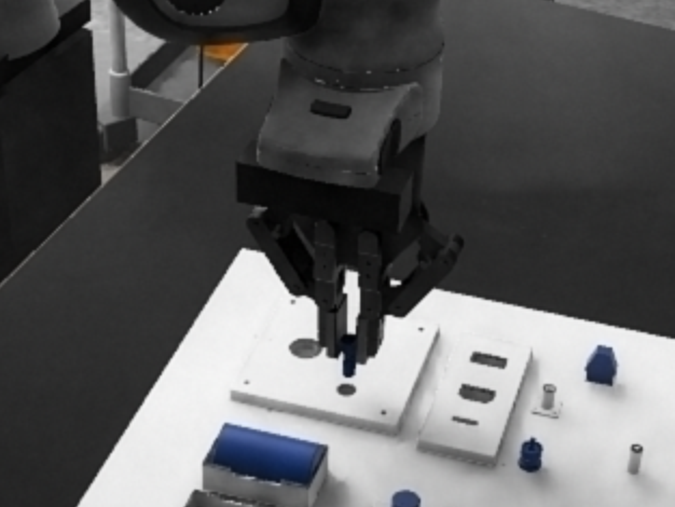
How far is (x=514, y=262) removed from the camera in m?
1.20

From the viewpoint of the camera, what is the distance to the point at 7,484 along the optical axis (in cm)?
99.3

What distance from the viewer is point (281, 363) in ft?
3.51

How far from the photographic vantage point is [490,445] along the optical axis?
3.313 ft

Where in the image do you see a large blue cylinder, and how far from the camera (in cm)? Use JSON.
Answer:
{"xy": [272, 464], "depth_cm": 96.3}

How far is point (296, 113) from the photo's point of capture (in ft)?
2.84

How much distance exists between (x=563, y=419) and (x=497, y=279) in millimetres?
164

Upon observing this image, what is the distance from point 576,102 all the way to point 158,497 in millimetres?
584

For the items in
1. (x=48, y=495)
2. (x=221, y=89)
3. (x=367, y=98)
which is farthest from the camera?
(x=221, y=89)

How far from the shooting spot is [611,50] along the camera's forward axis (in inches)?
57.90

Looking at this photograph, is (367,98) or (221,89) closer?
(367,98)

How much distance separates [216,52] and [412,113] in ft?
6.41

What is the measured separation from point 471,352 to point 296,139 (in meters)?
0.28

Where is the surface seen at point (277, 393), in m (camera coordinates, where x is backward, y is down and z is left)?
(-1.045, 0.089, 0.038)

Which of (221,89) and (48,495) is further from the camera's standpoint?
(221,89)

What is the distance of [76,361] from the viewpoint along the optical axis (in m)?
1.09

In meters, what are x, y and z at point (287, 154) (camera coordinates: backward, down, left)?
(-0.854, -0.051, 0.025)

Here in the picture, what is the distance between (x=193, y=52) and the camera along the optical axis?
112.89 inches
